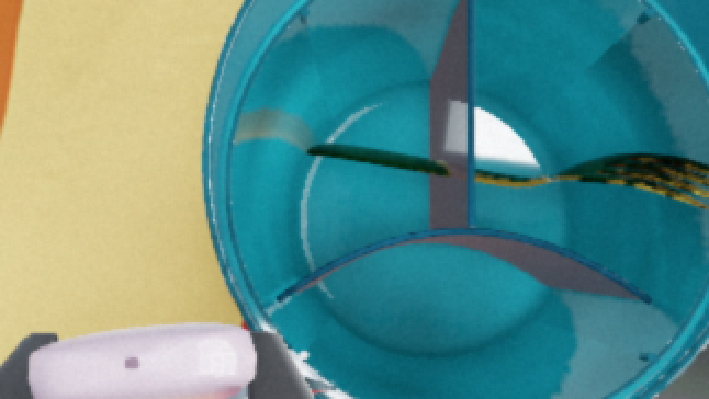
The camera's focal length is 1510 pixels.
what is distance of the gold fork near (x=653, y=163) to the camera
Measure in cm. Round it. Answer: 35 cm
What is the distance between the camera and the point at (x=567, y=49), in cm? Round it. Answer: 40 cm
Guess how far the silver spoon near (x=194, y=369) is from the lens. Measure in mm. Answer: 127 mm
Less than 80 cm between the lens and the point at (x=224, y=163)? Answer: yep
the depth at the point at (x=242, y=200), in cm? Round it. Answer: 36 cm
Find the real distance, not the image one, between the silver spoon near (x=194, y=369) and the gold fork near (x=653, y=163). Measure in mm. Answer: 237 mm
